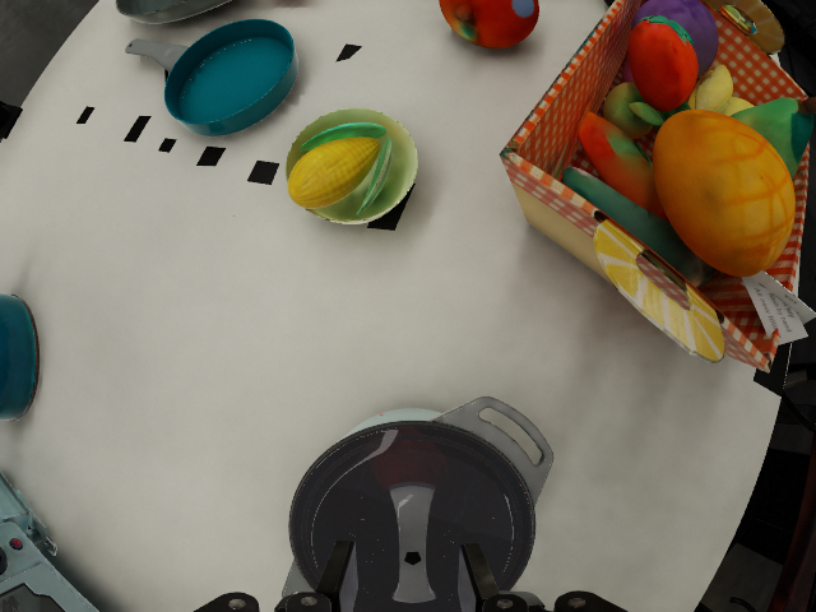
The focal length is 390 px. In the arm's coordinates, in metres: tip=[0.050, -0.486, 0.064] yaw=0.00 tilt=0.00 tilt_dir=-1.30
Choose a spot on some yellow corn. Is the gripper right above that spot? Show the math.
Yellow corn: pixel (348, 161)
Spot straight below the gripper: (407, 552)
Error right in the image ~ -0.031 m
Error up in the image ~ 0.183 m
Image right, in the arm's axes = (cos(yaw), sin(yaw)) = (cos(0.00), sin(0.00)) = (1.000, 0.000)
Image up, in the arm's axes = (-sin(yaw), cos(yaw)) = (0.000, 1.000)
Move = error right * image right + error up * image up = -0.031 * (1.000, 0.000) + 0.183 * (0.000, 1.000) = (-0.031, 0.183) m
Target = tip + move = (0.050, -0.486) + (-0.031, 0.183) = (0.019, -0.303) m
Distance to move = sqrt((-0.031)**2 + 0.183**2) = 0.186 m
Lined up (within 0.02 m)? 0.186 >= 0.02, so no
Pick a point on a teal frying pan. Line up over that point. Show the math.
Teal frying pan: pixel (233, 74)
Spot straight below the gripper: (407, 552)
Error right in the image ~ -0.146 m
Error up in the image ~ 0.311 m
Image right, in the arm's axes = (cos(yaw), sin(yaw)) = (cos(0.00), sin(0.00)) = (1.000, 0.000)
Image up, in the arm's axes = (-sin(yaw), cos(yaw)) = (0.000, 1.000)
Move = error right * image right + error up * image up = -0.146 * (1.000, 0.000) + 0.311 * (0.000, 1.000) = (-0.146, 0.311) m
Target = tip + move = (0.050, -0.486) + (-0.146, 0.311) = (-0.096, -0.175) m
Distance to move = sqrt((-0.146)**2 + 0.311**2) = 0.344 m
Lined up before moving (within 0.02 m)? 0.344 >= 0.02, so no
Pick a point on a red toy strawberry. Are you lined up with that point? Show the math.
Red toy strawberry: pixel (650, 45)
Spot straight below the gripper: (407, 552)
Error right in the image ~ 0.146 m
Error up in the image ~ 0.255 m
Image right, in the arm's axes = (cos(yaw), sin(yaw)) = (cos(0.00), sin(0.00)) = (1.000, 0.000)
Image up, in the arm's axes = (-sin(yaw), cos(yaw)) = (0.000, 1.000)
Move = error right * image right + error up * image up = 0.146 * (1.000, 0.000) + 0.255 * (0.000, 1.000) = (0.146, 0.255) m
Target = tip + move = (0.050, -0.486) + (0.146, 0.255) = (0.196, -0.231) m
Distance to move = sqrt(0.146**2 + 0.255**2) = 0.294 m
Lined up (within 0.02 m)? 0.294 >= 0.02, so no
